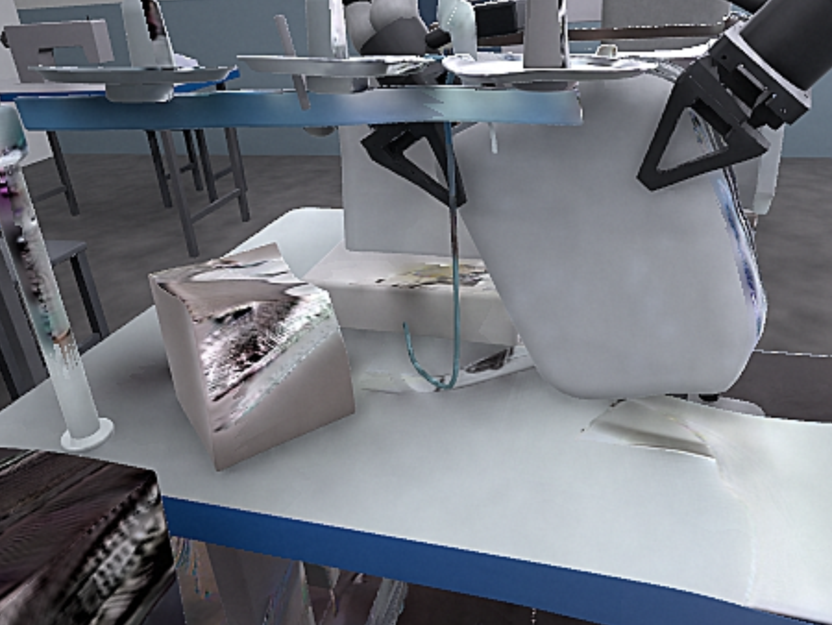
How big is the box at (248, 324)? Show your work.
True span ≈ 16.2 cm
Endpoints: (231, 255), (279, 443)
Span in the image = √((279 − 231)² + (443 − 255)²) = 194 px
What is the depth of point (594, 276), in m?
0.48
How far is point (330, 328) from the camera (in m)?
0.49
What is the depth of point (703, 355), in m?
0.46
